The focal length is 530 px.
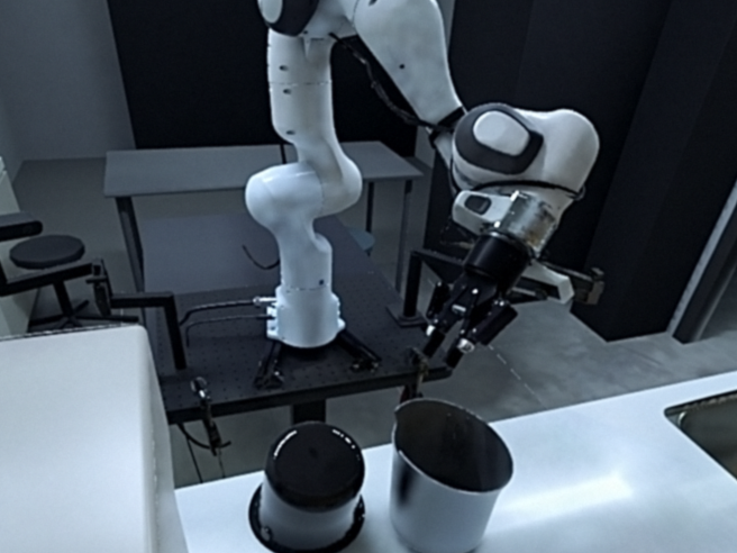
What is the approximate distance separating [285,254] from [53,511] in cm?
86.6

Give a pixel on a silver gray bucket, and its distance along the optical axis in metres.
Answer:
(448, 470), 0.789 metres

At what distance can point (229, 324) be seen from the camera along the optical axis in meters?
1.344

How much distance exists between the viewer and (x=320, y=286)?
1.171 meters

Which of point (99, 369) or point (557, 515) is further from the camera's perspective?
point (557, 515)

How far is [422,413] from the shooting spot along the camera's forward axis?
2.432 feet

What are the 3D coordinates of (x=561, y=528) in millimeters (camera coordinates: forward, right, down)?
(732, 287, 377)

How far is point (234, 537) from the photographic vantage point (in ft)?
2.250

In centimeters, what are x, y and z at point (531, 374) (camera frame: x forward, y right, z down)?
(251.6, 78.5, 49.8)

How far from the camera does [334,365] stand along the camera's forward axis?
1.209 m

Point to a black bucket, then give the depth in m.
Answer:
[298,515], 0.613 m

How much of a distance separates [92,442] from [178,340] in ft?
2.703

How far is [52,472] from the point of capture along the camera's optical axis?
1.020 ft

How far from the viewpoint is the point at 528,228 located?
26.87 inches

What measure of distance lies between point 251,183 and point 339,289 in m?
0.560

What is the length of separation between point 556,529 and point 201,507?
1.727ft

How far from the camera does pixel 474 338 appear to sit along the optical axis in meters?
0.662
